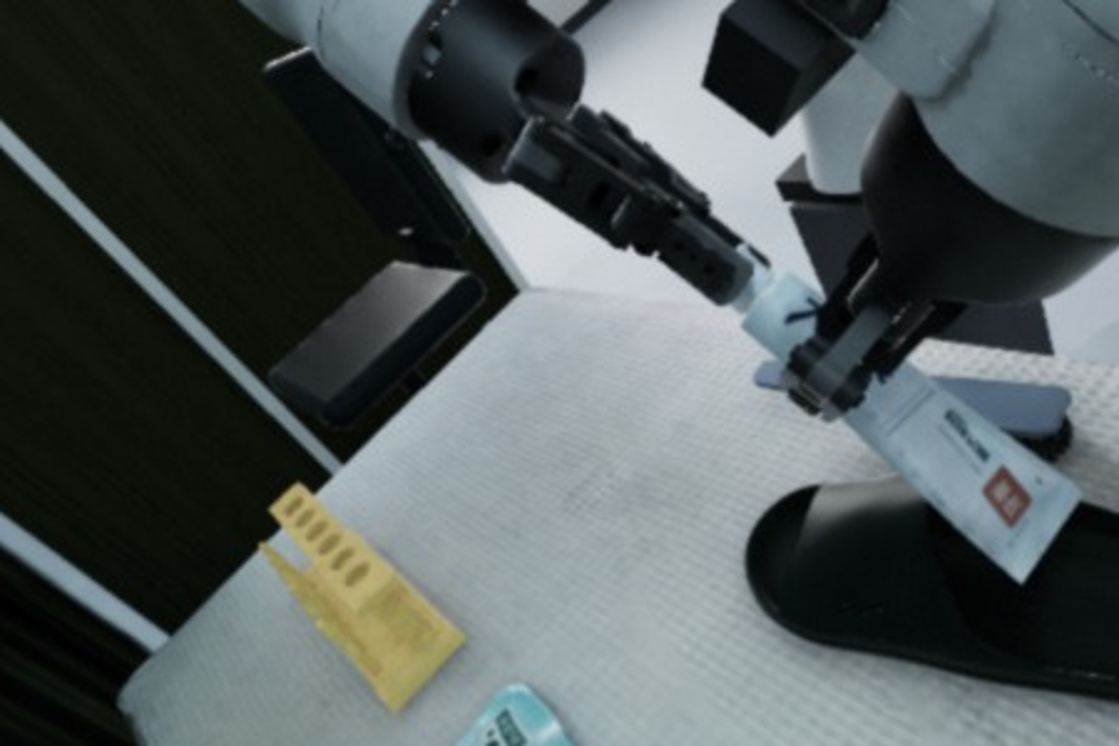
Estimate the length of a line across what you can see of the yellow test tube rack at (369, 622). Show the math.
Real size ~ 6.7 cm
Edges: (315, 628), (382, 558)
Size in pixels = sqrt((382 - 315)**2 + (628 - 558)**2) = 97 px
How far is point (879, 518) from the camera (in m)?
0.437
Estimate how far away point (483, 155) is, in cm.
37.3
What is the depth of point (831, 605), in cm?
45.2
